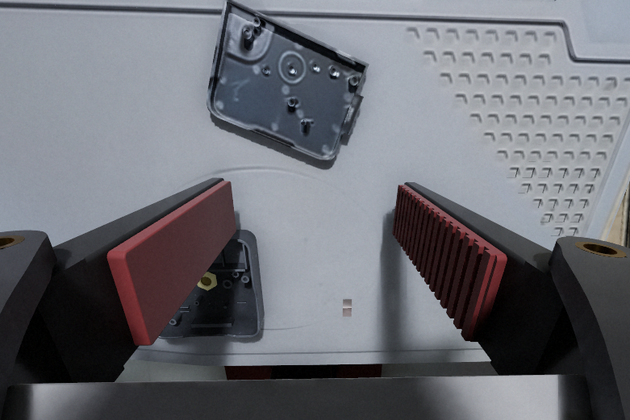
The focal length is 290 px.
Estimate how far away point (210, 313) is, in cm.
16.0
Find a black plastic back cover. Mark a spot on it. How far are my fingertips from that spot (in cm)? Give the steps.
Where the fingertips would meet: pixel (315, 203), depth ≈ 12.4 cm
Black plastic back cover: pixel (284, 63), depth ≈ 11.6 cm
Forward = object depth − fingertip depth = 11.6 − 12.4 = -0.8 cm
Right of the fingertips ≈ -1.2 cm
Down from the fingertips ≈ -5.6 cm
Straight-line distance = √(forward² + right² + down²) = √((-0.8)² + (-1.2)² + (-5.6)²) = 5.8 cm
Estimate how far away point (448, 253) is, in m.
0.07
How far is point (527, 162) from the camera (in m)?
0.14
